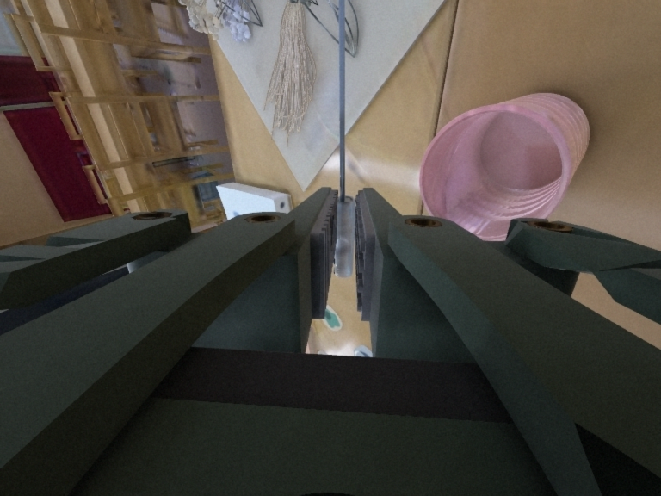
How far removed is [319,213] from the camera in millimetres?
74

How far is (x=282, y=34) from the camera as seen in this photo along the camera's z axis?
1.139ft

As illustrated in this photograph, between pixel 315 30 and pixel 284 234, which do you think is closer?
pixel 284 234

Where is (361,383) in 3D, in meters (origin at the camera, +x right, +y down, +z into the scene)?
(0.002, 0.010, 0.020)

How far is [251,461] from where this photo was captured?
15 millimetres

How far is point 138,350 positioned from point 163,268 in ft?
0.040

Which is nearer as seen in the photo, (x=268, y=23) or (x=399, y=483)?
(x=399, y=483)

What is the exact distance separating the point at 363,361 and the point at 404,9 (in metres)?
0.318

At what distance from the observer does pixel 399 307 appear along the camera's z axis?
44 mm

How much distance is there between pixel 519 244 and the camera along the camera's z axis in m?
0.043

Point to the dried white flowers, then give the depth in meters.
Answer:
(196, 18), 0.368 meters

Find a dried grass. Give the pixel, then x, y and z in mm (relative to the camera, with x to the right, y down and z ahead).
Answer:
(292, 27), at (-47, -273, 331)

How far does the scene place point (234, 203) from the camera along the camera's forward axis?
0.569 m

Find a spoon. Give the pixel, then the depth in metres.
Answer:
[344,237], 0.120 metres

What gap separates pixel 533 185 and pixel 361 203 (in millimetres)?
205

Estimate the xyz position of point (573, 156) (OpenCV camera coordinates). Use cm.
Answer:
(12.0, -4.5, 13.2)

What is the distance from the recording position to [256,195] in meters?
0.487

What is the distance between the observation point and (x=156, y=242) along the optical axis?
0.042m

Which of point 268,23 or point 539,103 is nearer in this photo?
point 539,103

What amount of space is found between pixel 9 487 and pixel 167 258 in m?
0.021
